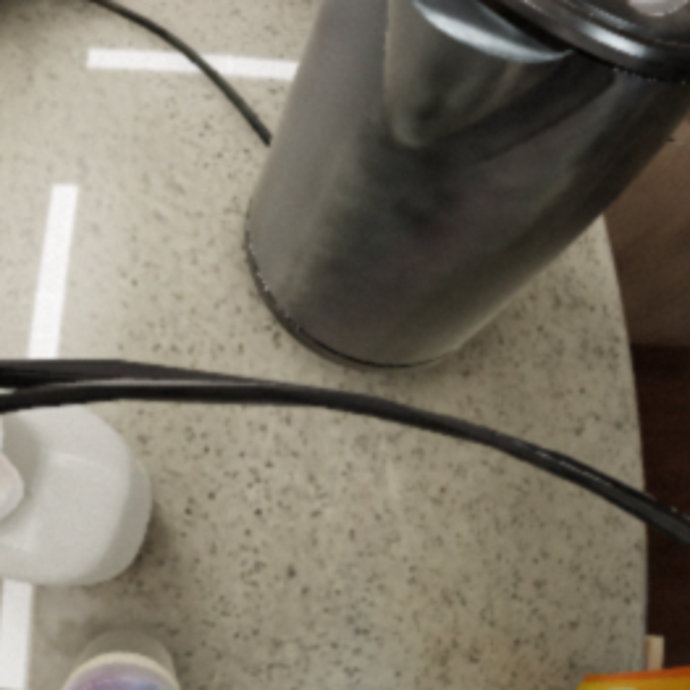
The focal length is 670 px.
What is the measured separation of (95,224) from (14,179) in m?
0.058

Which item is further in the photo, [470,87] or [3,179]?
[3,179]

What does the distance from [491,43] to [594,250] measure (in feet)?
1.051

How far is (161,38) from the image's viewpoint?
0.396m

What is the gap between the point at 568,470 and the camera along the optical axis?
0.409 feet

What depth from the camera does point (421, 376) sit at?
14.69 inches

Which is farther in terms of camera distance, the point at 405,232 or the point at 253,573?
the point at 253,573

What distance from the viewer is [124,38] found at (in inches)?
15.44

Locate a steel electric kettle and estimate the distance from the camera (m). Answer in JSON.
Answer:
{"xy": [386, 166], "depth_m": 0.218}

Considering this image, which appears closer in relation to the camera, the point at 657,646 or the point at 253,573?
the point at 253,573

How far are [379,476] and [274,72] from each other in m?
0.260

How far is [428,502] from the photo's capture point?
1.157ft

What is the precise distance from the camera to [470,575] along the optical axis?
34.7 cm

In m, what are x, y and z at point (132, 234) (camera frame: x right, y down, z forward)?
(-0.115, -0.061, 0.351)

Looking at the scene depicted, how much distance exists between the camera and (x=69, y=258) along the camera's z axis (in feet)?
1.103

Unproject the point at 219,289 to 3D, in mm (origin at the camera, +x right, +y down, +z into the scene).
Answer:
(-67, -30, 355)

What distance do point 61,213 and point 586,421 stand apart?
13.08 inches

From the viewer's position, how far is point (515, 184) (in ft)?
0.665
